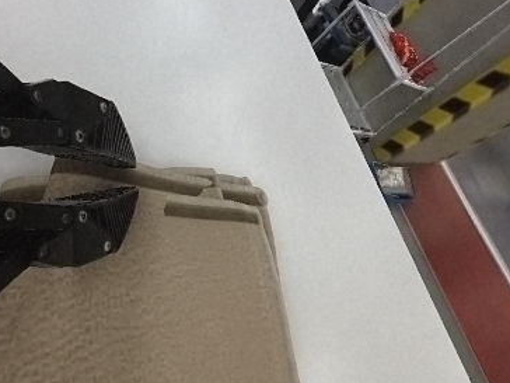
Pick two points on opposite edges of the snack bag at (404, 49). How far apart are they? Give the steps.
True span ≈ 19.5 cm
Endpoints: (396, 32), (412, 64)
Span in pixels = √((412 − 396)² + (64 − 32)²) = 36 px
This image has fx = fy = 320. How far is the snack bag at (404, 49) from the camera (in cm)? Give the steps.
Depth = focal length × true span ÷ span in pixels = 320 × 19.5 ÷ 36 = 173.3 cm
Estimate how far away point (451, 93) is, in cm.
164.4
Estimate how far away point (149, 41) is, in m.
0.301
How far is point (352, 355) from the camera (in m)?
0.254
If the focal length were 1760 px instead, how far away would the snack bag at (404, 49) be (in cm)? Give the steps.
Depth = focal length × true span ÷ span in pixels = 1760 × 19.5 ÷ 36 = 953.3 cm
